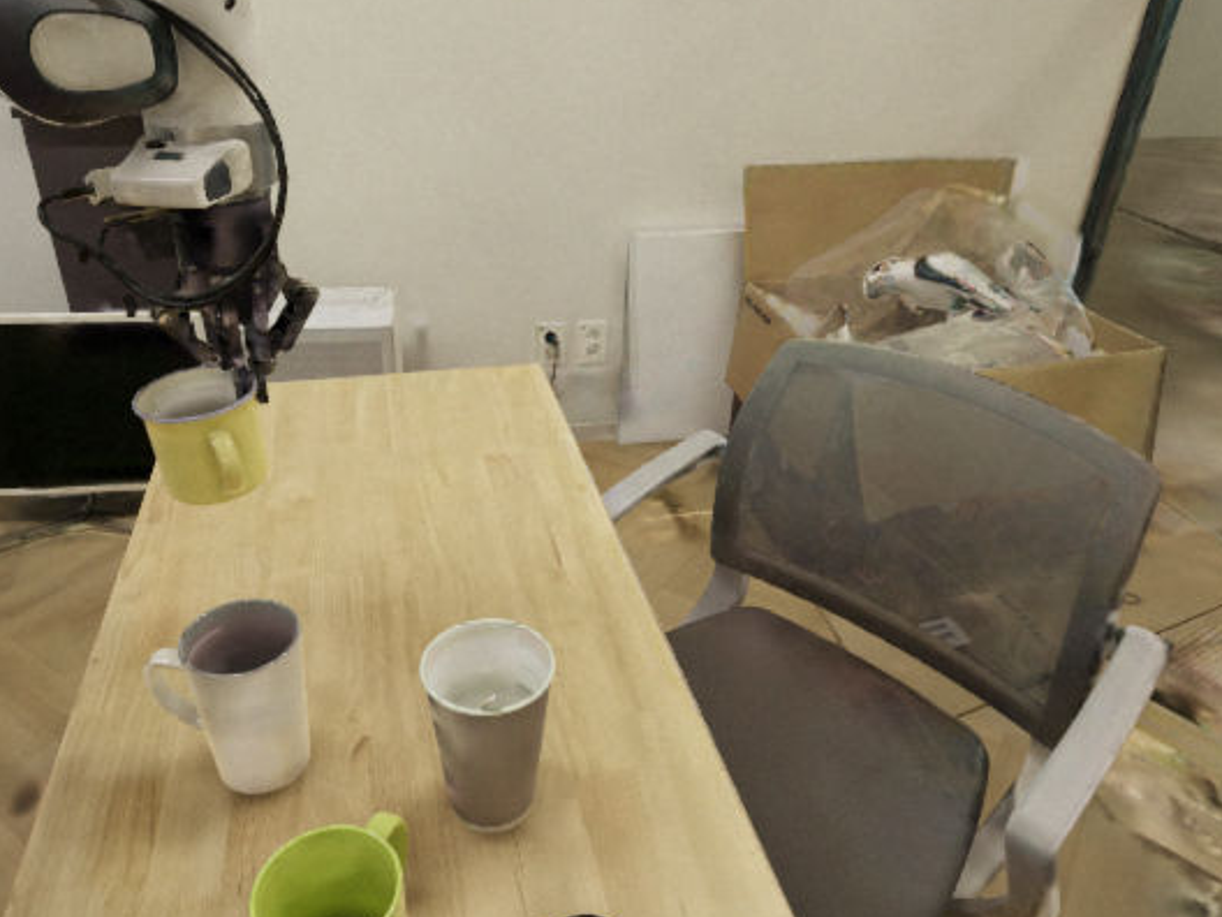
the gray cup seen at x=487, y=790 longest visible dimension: 14.9 cm
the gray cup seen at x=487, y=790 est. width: 7.9 cm
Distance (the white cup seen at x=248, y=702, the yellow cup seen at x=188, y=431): 21.7 cm
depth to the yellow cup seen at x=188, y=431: 71.5 cm
